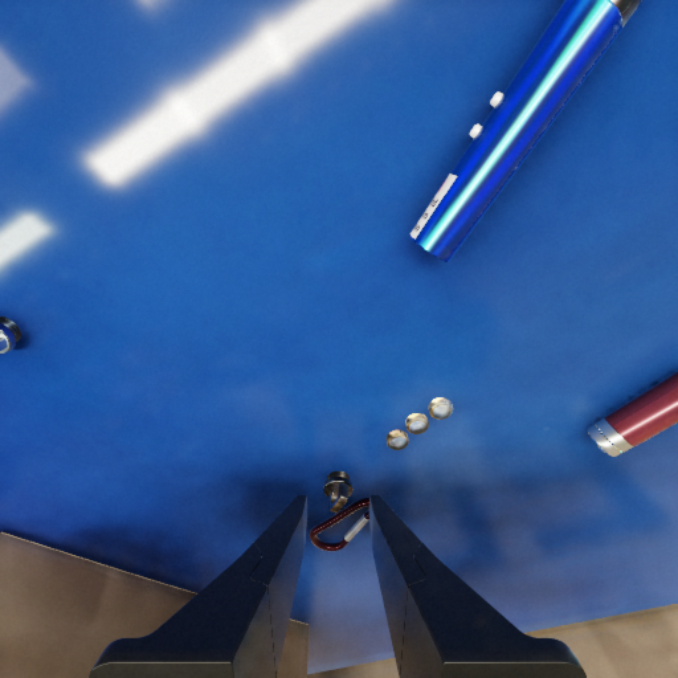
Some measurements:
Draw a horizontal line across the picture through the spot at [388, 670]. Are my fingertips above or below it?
above
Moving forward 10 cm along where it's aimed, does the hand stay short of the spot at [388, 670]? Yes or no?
no
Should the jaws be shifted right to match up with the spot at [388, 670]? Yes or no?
yes
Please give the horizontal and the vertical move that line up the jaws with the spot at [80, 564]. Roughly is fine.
13 cm to the left; 6 cm down
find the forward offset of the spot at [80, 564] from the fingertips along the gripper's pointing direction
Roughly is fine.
2 cm
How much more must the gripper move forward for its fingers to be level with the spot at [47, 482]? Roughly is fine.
1 cm
